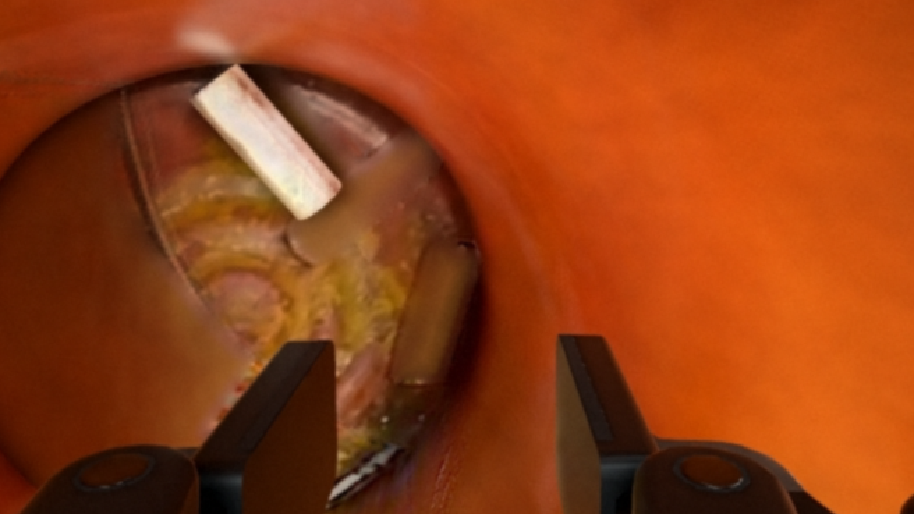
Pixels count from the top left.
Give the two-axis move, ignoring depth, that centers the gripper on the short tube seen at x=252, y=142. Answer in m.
Left by 0.080 m, up by 0.031 m.

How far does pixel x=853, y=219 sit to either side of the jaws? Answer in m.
Right by 0.071 m.

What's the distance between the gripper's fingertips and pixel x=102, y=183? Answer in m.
Approximately 0.209 m.

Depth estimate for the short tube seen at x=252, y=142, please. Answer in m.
Approximately 0.249 m.

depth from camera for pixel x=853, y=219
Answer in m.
Approximately 0.119 m.

